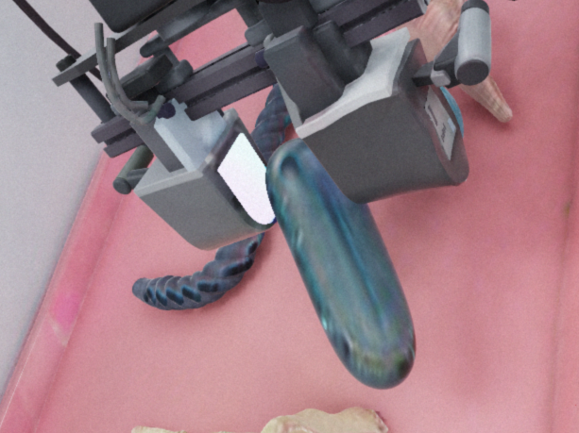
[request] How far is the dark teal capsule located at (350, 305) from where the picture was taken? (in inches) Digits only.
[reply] 5.7
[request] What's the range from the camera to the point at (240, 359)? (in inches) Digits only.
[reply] 9.3
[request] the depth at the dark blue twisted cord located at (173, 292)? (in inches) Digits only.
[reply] 10.2
